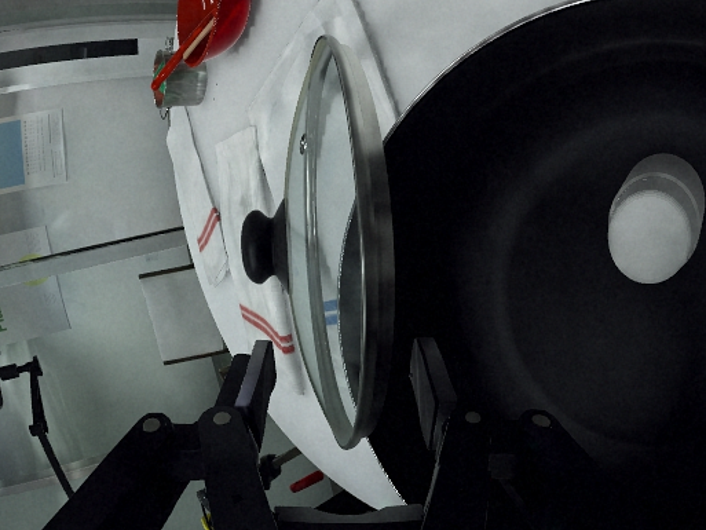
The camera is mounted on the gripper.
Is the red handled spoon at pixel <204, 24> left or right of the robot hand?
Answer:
Left.
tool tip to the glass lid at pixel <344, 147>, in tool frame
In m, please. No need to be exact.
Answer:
Right 0.00 m, up 0.07 m, forward 0.01 m.
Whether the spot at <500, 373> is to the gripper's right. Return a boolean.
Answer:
True
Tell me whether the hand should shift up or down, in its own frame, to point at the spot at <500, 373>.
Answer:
Down.
